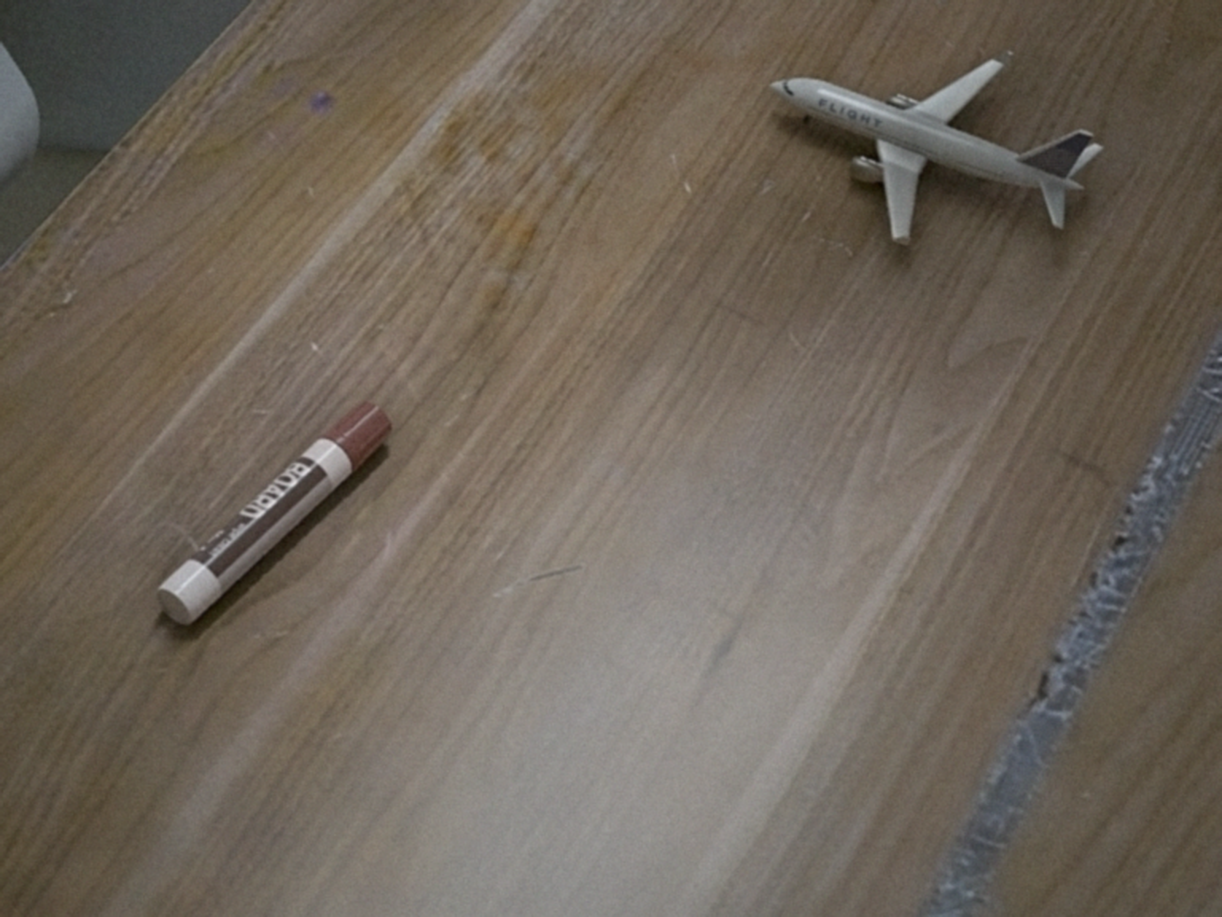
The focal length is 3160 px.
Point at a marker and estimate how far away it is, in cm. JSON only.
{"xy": [237, 554], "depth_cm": 121.7}
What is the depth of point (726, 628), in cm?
123.2
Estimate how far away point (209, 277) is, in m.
1.329
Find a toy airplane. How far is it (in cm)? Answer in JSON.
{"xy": [902, 142], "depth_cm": 138.3}
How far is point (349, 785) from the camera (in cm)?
117.5
